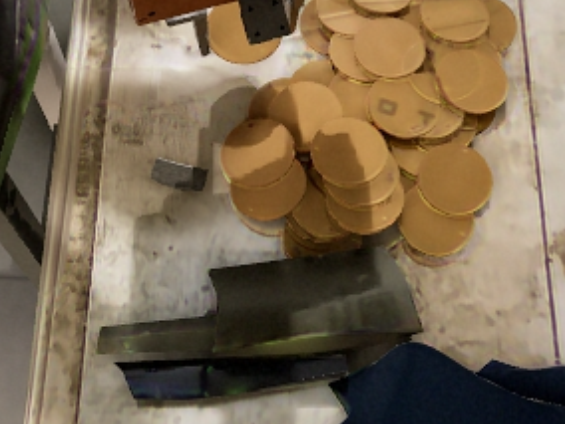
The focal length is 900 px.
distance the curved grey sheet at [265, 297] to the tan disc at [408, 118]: 0.18 m
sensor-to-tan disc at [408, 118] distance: 0.68 m
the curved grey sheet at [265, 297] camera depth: 0.62 m
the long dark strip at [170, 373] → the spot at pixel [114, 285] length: 0.08 m
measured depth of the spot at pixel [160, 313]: 0.63 m
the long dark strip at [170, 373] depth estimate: 0.61 m
